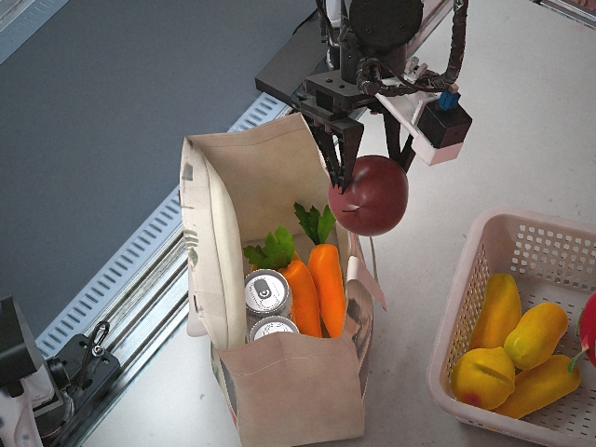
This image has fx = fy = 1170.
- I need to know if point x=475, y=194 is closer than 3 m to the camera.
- yep
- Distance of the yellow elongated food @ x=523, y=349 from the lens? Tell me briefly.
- 1.25 m from the camera.
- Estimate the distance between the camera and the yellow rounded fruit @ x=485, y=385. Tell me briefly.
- 1.23 m or so.
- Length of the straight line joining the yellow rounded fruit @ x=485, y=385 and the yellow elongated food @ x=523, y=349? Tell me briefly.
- Close to 0.06 m.
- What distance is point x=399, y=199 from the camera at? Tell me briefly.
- Somewhere near 1.03 m.
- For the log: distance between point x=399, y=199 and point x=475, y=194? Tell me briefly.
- Best guess: 0.45 m.
